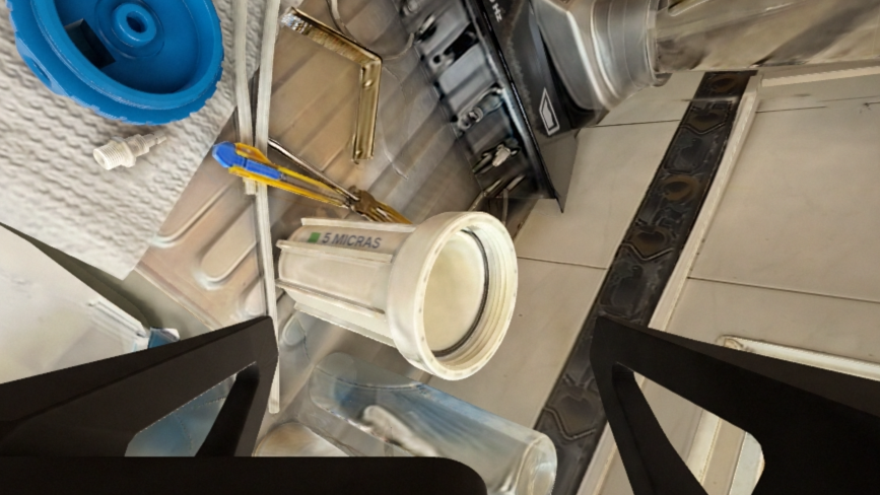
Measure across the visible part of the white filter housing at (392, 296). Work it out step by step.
Actual span ≈ 18.9 cm
Opposite edges: (291, 296), (515, 296)
Span in pixels = 515 − 291 = 224 px
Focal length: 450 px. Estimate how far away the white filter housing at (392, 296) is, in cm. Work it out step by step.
Depth = focal length × actual span ÷ span in pixels = 450 × 18.9 ÷ 224 = 38.0 cm
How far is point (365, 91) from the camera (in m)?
0.418
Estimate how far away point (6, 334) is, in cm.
39.2
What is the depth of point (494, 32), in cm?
40.1
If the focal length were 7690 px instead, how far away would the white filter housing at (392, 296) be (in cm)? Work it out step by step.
Depth = focal length × actual span ÷ span in pixels = 7690 × 18.9 ÷ 224 = 648.8 cm
